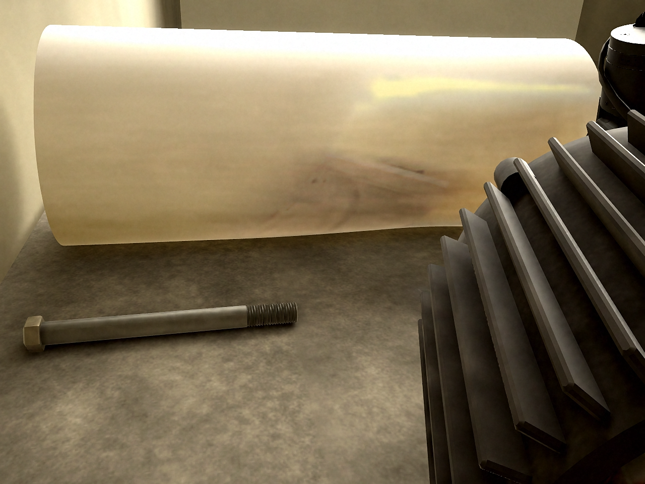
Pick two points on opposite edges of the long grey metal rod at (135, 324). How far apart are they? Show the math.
Actual span ≈ 24.1 cm
Edges: (23, 335), (297, 310)
Apparent span = √((297 − 23)² + (335 − 310)²) = 275 px
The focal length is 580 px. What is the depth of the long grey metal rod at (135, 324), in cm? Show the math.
Distance from the camera = focal length × actual span / apparent span = 580 × 24.1 / 275 = 50.8 cm
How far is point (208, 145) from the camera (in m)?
0.586
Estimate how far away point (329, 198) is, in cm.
64.3
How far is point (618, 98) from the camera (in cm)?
45.6
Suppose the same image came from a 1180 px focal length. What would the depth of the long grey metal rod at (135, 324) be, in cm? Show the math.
Distance from the camera = focal length × actual span / apparent span = 1180 × 24.1 / 275 = 103.4 cm
